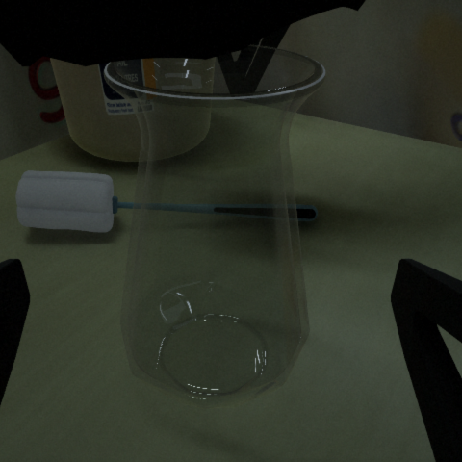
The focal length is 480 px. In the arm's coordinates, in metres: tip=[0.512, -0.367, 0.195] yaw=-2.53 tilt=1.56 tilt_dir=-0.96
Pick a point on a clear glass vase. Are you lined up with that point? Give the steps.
Clear glass vase: pixel (205, 351)
Spot straight below the gripper: below the picture
Offset right in the picture ≈ -0.002 m
Offset up in the picture ≈ 0.054 m
Picture right, in the arm's axes = (cos(yaw), sin(yaw)) = (cos(-2.53), sin(-2.53)) = (-0.819, -0.574)
Picture up, in the arm's axes = (-sin(yaw), cos(yaw)) = (0.574, -0.819)
Move = offset right * picture right + offset up * picture up = -0.002 * (-0.819, -0.574) + 0.054 * (0.574, -0.819) = (0.033, -0.043) m
New position = tip + move = (0.512, -0.367) + (0.033, -0.043) = (0.545, -0.410) m
Distance to move = sqrt(0.033^2 + (-0.043)^2) = 0.054 m
Lined up (within 0.02 m)? 0.054 >= 0.02, so no
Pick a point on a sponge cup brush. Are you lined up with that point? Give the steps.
Sponge cup brush: pixel (64, 203)
Spot straight below the gripper: below the picture
Offset right in the picture ≈ -0.120 m
Offset up in the picture ≈ 0.232 m
Picture right, in the arm's axes = (cos(yaw), sin(yaw)) = (cos(-2.53), sin(-2.53)) = (-0.819, -0.574)
Picture up, in the arm's axes = (-sin(yaw), cos(yaw)) = (0.574, -0.819)
Move = offset right * picture right + offset up * picture up = -0.120 * (-0.819, -0.574) + 0.232 * (0.574, -0.819) = (0.231, -0.121) m
New position = tip + move = (0.512, -0.367) + (0.231, -0.121) = (0.743, -0.488) m
Distance to move = sqrt(0.231^2 + (-0.121)^2) = 0.261 m
Lined up (within 0.02 m)? 0.261 >= 0.02, so no
